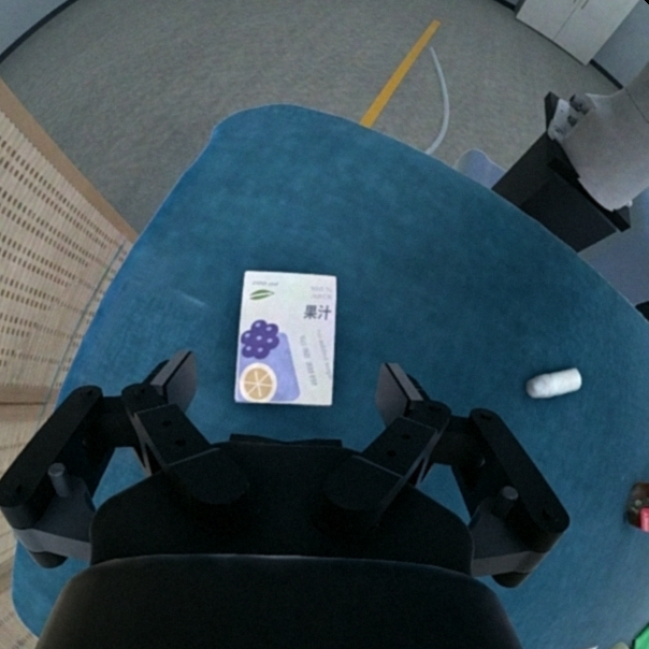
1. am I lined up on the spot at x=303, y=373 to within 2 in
Yes.
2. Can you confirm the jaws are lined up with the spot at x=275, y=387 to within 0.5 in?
No.
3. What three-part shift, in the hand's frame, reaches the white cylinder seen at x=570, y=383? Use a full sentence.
Along the gripper's own axes, the white cylinder seen at x=570, y=383 is offset from the fingertips by 11 in to the right, 2 in down and 3 in forward.
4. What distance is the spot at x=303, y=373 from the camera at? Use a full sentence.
In camera coordinates, the spot at x=303, y=373 has a depth of 8 in.
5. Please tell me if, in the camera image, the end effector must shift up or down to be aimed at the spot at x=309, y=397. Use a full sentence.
In image space, the end effector points at the spot at x=309, y=397 after moving down.
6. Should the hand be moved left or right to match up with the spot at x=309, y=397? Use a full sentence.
In the photo, the spot at x=309, y=397 is found to the right of the gripper.
